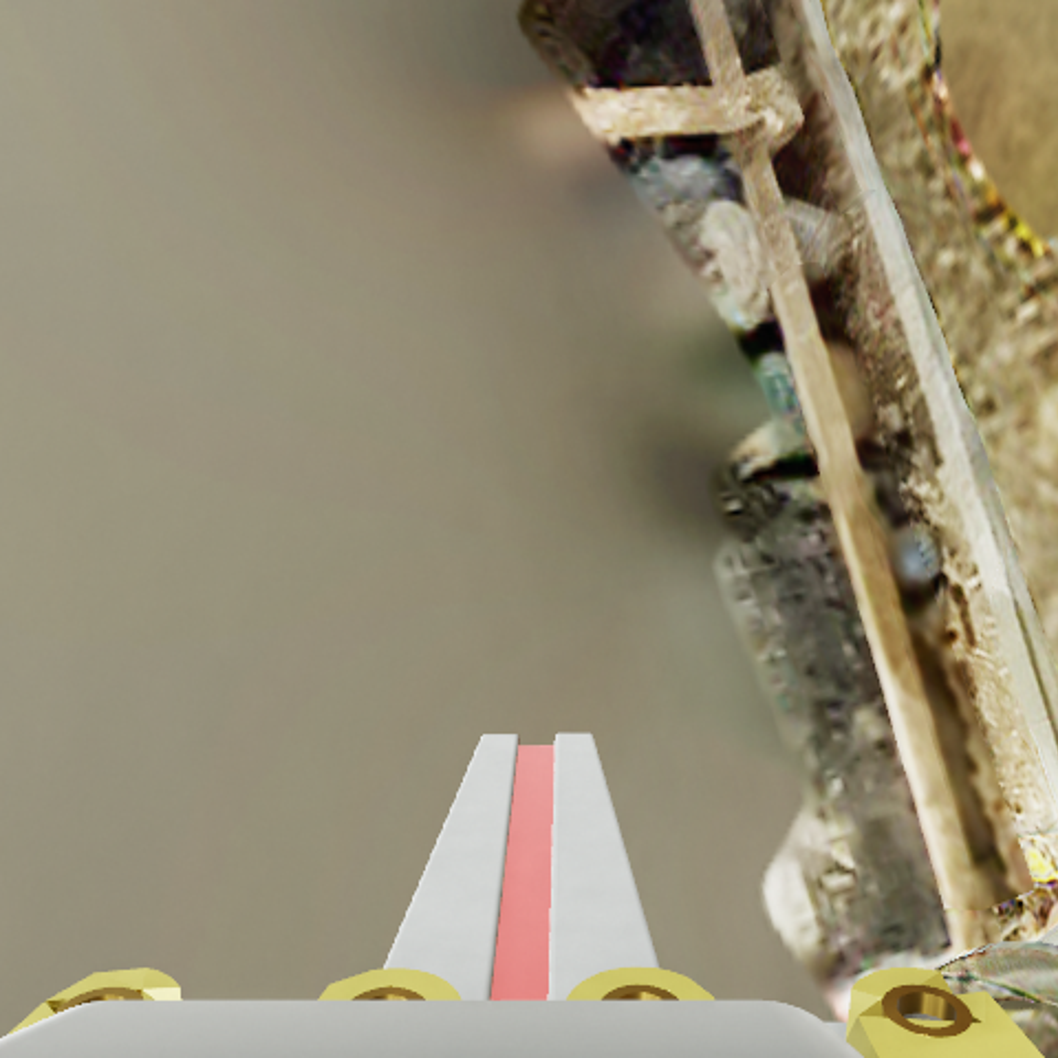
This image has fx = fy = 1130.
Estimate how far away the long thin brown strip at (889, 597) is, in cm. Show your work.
Real size ≈ 83.9 cm
Endpoints: (782, 275), (992, 905)
Size in pixels = √((992 − 782)² + (905 − 275)²) = 664 px
Distance = focal length × real size / size in pixels = 1130 × 83.9 / 664 = 142.8 cm
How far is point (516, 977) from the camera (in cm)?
9.2
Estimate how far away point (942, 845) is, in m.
1.379
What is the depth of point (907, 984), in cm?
8.1
